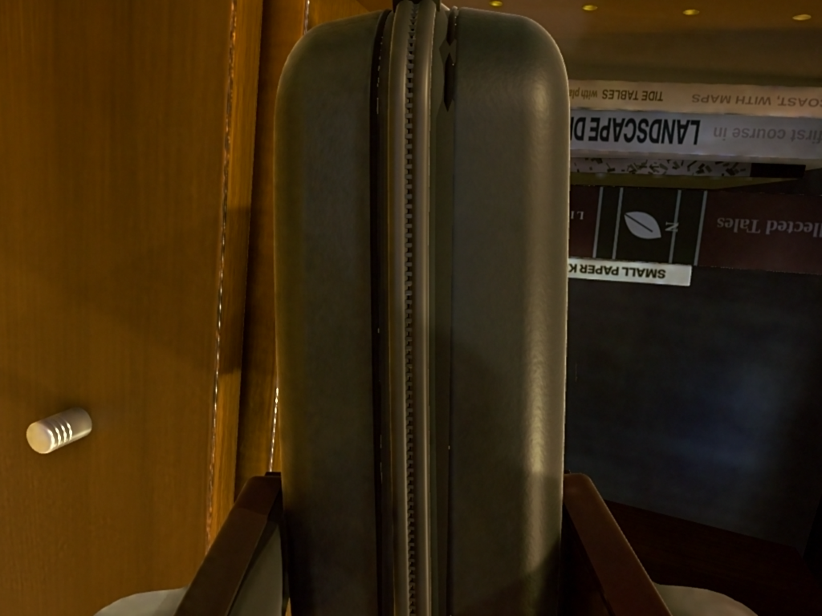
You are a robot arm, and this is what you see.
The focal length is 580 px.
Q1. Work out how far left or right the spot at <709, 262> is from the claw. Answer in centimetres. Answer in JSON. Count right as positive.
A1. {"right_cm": 15.2}

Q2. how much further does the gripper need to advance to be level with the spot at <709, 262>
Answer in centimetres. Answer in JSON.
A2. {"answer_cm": 20.2}

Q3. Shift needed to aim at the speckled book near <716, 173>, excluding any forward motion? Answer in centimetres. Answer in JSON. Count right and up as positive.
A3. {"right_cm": 15.4, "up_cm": 6.2}

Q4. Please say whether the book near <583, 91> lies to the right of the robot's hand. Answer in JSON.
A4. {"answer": true}

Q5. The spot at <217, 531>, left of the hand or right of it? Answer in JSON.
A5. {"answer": "left"}

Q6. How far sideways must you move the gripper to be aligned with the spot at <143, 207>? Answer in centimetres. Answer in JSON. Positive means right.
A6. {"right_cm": -9.1}

